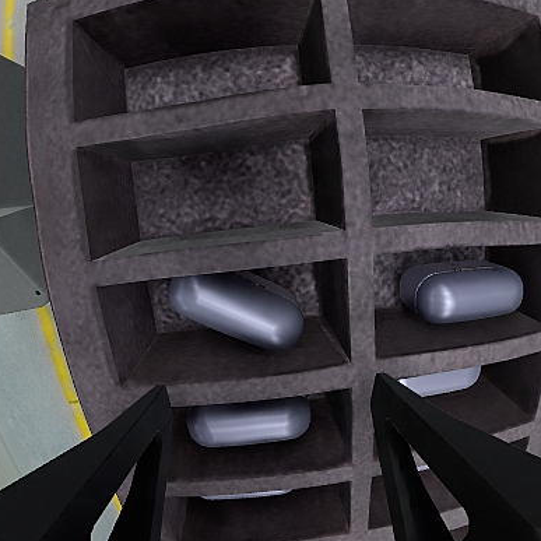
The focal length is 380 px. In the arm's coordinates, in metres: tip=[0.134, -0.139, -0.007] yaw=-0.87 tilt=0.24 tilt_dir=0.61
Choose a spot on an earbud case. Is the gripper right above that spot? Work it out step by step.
Earbud case: at (425, 294)
Spot straight below the gripper: (265, 346)
Gap right in the picture ≈ 0.069 m
Gap up in the picture ≈ 0.019 m
Picture right, in the arm's axes = (cos(yaw), sin(yaw)) = (cos(-0.87), sin(-0.87)) = (0.645, -0.764)
Picture up, in the arm's axes = (-sin(yaw), cos(yaw)) = (0.764, 0.645)
Move = gap right × picture right + gap up × picture up = 0.069 × (0.645, -0.764) + 0.019 × (0.764, 0.645) = (0.059, -0.040) m
New position = tip + move = (0.134, -0.139) + (0.059, -0.040) = (0.193, -0.179) m
Length of the move = √(0.059² + (-0.040)²) = 0.071 m
Lined up (within 0.02 m)? 0.071 ≥ 0.02, so no
